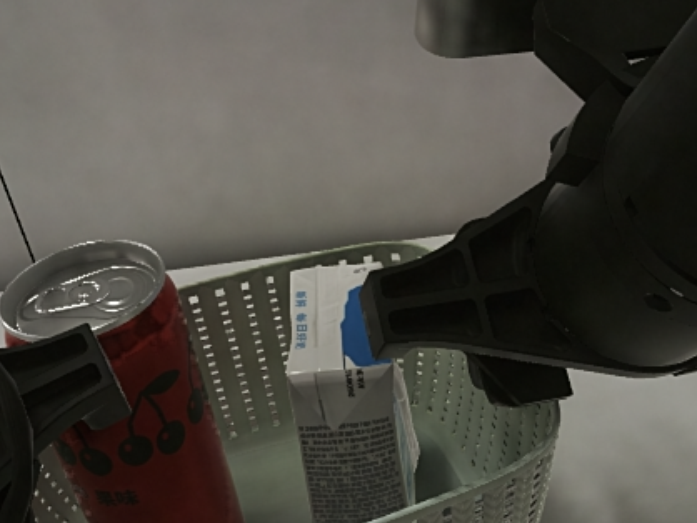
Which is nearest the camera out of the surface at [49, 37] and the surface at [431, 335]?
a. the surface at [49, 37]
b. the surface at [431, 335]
b
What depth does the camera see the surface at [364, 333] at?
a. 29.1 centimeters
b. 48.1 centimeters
a
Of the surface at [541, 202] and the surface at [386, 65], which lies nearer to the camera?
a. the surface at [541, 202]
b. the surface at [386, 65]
a
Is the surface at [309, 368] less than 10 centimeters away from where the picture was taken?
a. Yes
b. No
b
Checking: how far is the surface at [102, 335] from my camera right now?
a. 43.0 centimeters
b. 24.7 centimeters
b
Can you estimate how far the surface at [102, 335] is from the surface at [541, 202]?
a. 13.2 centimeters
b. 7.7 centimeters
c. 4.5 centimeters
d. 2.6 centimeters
a
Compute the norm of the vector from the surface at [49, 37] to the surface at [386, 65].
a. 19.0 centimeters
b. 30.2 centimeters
a
